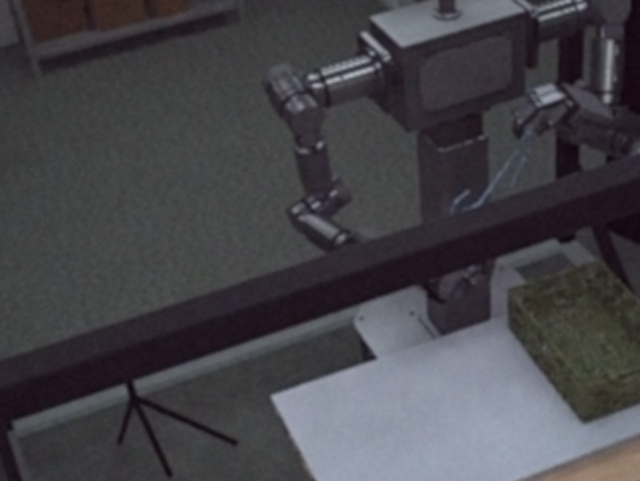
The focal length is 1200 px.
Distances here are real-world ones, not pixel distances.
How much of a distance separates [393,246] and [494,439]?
1659 mm

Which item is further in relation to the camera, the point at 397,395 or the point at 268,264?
the point at 268,264

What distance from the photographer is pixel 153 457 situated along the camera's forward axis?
3.592 m

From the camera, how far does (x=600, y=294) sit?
117.59 inches

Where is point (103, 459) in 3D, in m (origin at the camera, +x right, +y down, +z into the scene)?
(-0.654, 0.664, 3.607)

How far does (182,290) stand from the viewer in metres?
4.227

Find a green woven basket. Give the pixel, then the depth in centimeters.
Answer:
[608,401], 265.9 centimeters

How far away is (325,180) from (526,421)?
72.2 centimetres

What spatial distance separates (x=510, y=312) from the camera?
114.84 inches

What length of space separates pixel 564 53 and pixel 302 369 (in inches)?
50.91

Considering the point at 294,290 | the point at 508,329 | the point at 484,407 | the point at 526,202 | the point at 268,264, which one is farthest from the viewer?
the point at 268,264

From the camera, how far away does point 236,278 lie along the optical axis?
425.0 cm

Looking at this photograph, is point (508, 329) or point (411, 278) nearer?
point (411, 278)

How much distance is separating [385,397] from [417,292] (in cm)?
69.1

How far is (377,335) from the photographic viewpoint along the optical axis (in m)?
3.323

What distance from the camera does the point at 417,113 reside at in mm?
2765

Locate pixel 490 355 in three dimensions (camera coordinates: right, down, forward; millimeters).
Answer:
(414, 279, 2888)

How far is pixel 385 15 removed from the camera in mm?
2782
